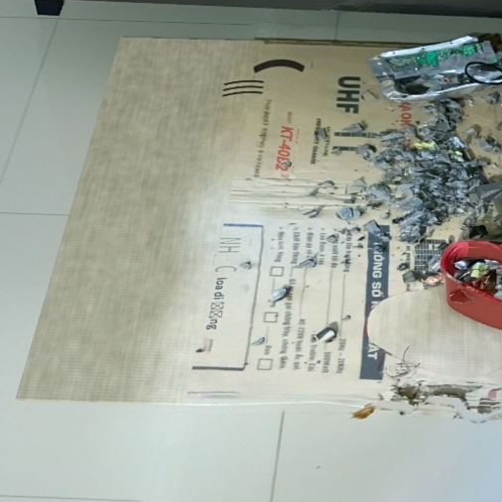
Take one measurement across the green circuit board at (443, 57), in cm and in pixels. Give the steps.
Real size ~ 20.5 cm
Endpoints: (390, 66), (483, 51)
Apparent size = sqrt((483 - 390)**2 + (66 - 51)**2) = 94 px
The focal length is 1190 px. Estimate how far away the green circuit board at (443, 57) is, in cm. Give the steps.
Distance = focal length * real size / apparent size = 1190 * 20.5 / 94 = 259.5 cm
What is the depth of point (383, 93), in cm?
253.8
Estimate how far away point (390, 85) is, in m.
2.522
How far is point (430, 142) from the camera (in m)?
2.425
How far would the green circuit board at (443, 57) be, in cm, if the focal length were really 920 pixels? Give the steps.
Distance = focal length * real size / apparent size = 920 * 20.5 / 94 = 200.6 cm
